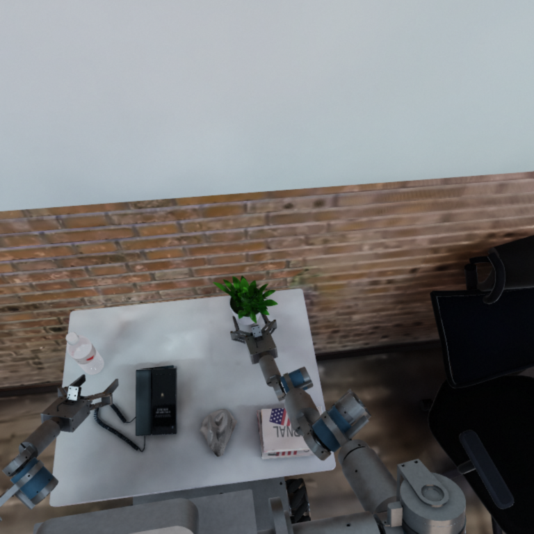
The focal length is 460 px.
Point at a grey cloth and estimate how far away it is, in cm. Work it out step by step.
Pixel: (219, 421)
Edges: (209, 445), (225, 408)
Span in the image = √((225 − 209)² + (445 − 408)²) = 40 px
Actual span ≈ 12.1 cm
Depth = focal length × actual span / span in the image = 460 × 12.1 / 40 = 139.2 cm
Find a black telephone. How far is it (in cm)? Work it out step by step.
Pixel: (166, 393)
Edges: (159, 367), (166, 434)
Span in the image = √((166 − 159)² + (434 − 367)²) = 67 px
Actual span ≈ 19.6 cm
Depth = focal length × actual span / span in the image = 460 × 19.6 / 67 = 134.6 cm
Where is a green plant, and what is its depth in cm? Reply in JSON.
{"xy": [253, 303], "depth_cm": 145.2}
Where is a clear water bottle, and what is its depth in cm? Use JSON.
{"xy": [92, 364], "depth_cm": 141.7}
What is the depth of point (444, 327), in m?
1.592
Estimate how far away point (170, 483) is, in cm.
131.6
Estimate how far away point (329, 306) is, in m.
1.850
